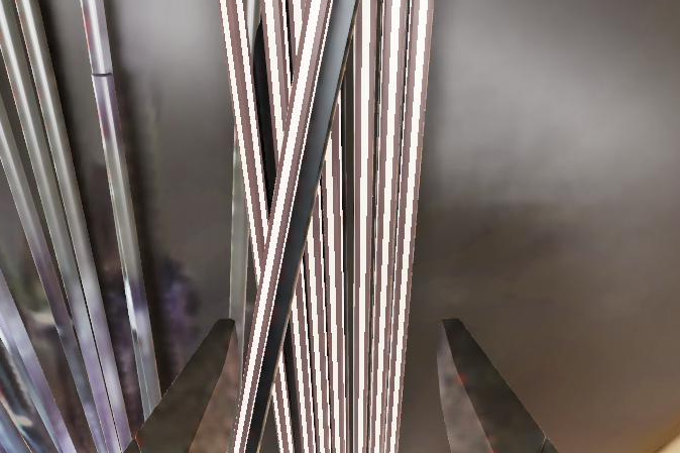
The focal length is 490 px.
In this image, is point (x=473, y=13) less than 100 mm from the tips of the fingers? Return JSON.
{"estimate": true}
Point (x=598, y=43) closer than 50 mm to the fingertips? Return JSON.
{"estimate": false}
